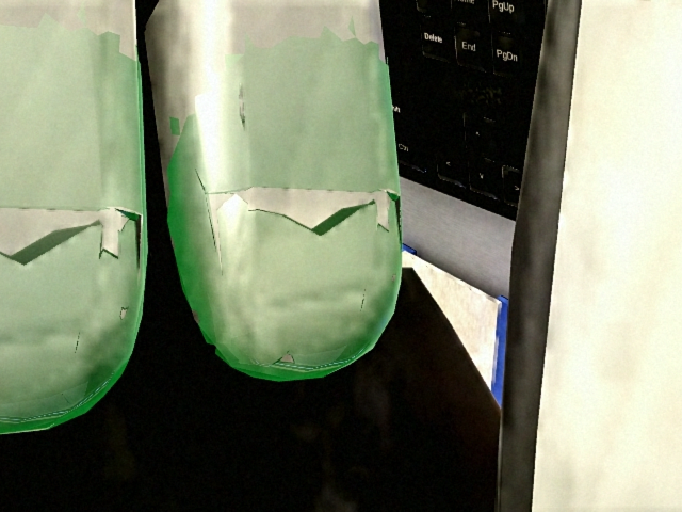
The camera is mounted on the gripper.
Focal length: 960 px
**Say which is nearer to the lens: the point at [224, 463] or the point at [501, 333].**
point at [224, 463]

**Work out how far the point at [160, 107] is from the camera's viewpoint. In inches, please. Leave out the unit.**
2.7

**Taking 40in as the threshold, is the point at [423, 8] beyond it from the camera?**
No.

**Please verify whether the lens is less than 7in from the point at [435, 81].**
No.

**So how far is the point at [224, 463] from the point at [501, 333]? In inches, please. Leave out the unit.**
14.7

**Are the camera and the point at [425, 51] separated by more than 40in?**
No.

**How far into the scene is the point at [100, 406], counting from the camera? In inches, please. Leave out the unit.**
3.4

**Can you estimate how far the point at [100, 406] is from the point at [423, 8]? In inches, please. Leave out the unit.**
12.4

